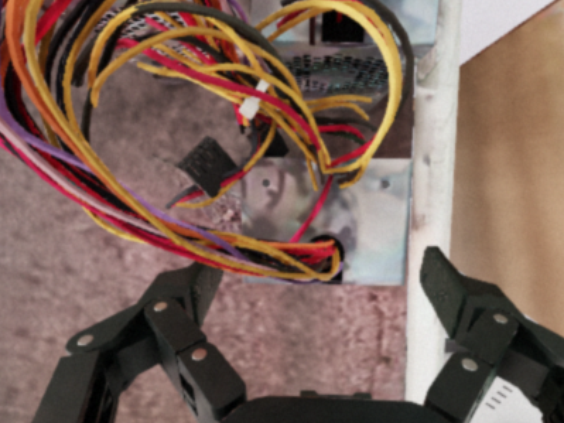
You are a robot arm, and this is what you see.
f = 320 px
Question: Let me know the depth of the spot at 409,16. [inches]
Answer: 5.7in.

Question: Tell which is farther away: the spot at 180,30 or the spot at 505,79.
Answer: The spot at 505,79.

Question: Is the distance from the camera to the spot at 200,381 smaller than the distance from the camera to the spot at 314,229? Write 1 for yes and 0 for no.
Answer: 1

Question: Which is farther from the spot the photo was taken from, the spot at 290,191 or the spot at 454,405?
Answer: The spot at 290,191.

